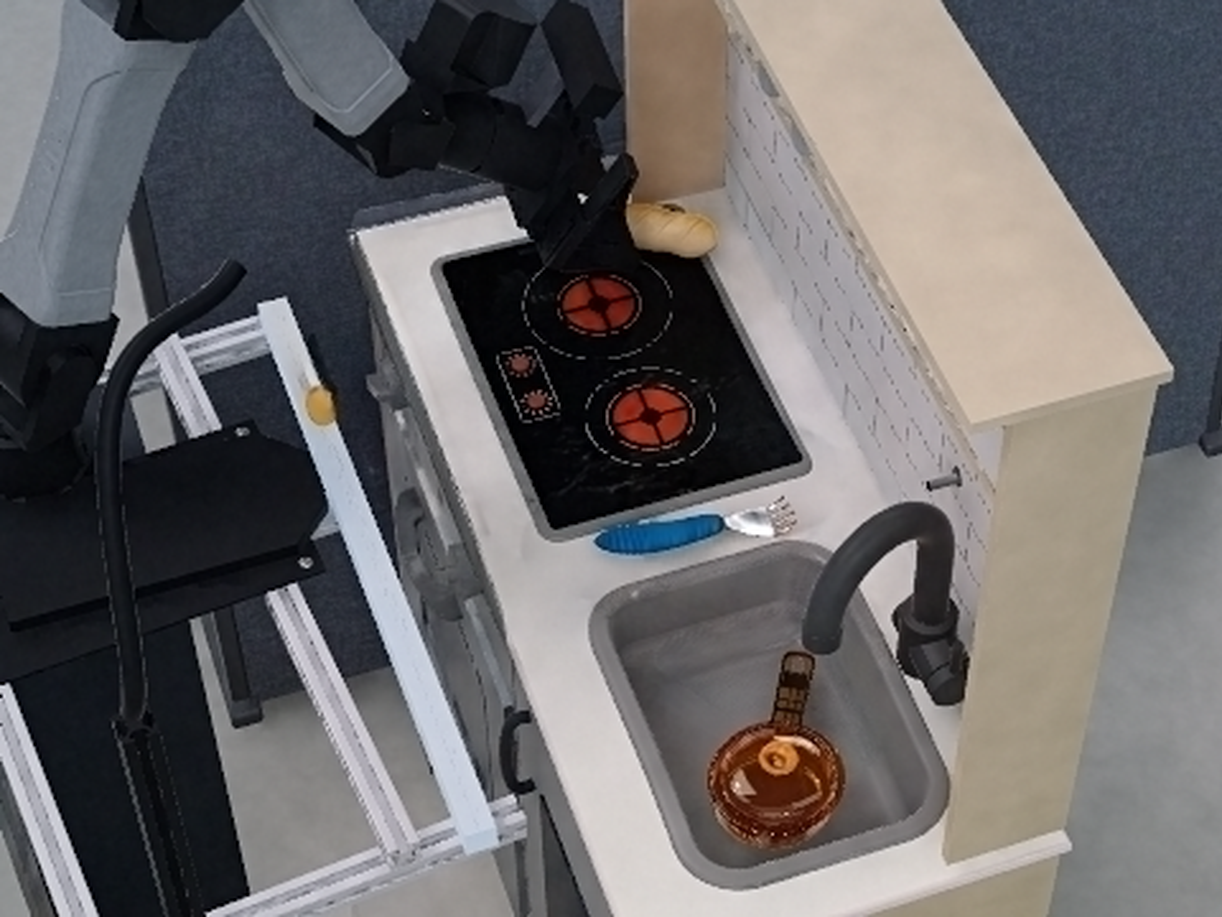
Estimate the amber clear lid near (754,775)'s real width, not how big it looks in the image. (Unit: centimetres) Round it. 9 centimetres
If I'm looking through this camera, how far away is the blue handled fork near (650,531)? (Unit: centimetres) Round it. 177 centimetres
